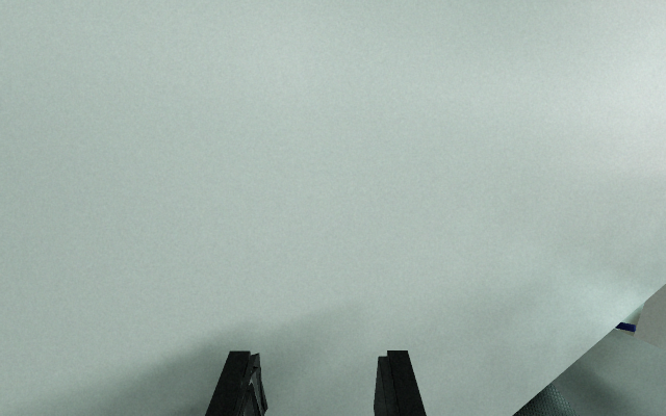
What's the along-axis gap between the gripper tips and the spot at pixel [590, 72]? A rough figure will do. Around 20 cm
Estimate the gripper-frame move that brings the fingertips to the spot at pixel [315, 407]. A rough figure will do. 0 cm left; 7 cm down; 3 cm forward
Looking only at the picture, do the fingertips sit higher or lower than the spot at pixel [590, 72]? Lower
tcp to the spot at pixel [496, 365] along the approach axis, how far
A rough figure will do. Around 12 cm
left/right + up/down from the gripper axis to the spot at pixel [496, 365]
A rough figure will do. 15 cm right; 15 cm down
